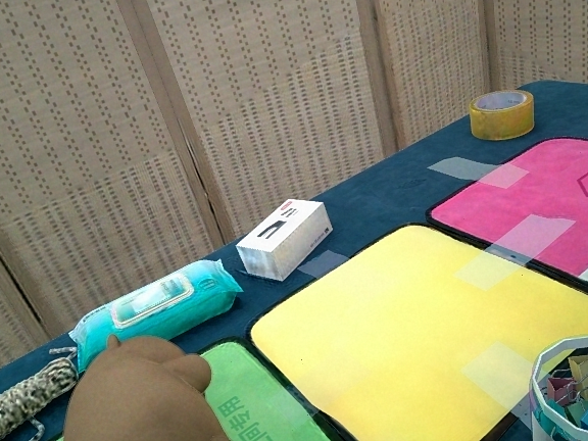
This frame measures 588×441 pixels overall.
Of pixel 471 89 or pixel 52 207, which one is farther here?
pixel 471 89

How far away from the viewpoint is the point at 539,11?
4.593ft

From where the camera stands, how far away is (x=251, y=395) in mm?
530

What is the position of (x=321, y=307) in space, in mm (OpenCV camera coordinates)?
(32, 103, 622)

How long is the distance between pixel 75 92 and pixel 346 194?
2.029 feet

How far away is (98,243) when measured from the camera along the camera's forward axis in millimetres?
1187

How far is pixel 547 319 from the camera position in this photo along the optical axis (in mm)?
521

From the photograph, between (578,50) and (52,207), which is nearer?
(52,207)

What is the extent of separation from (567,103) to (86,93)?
92.7 cm

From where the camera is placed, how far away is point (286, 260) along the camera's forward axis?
0.695m

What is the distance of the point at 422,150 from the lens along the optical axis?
92.4 cm

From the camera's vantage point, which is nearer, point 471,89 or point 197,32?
point 197,32

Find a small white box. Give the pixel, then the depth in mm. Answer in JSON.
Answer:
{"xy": [277, 234], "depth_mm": 708}

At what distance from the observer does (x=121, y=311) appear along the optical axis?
2.108ft

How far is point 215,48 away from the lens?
1.151 m

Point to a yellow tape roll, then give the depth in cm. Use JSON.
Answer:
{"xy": [490, 107], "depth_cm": 94.0}

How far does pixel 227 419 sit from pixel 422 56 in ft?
3.591

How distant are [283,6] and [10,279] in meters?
0.825

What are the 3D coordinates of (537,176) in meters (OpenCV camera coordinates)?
(0.344, -0.063, 0.752)
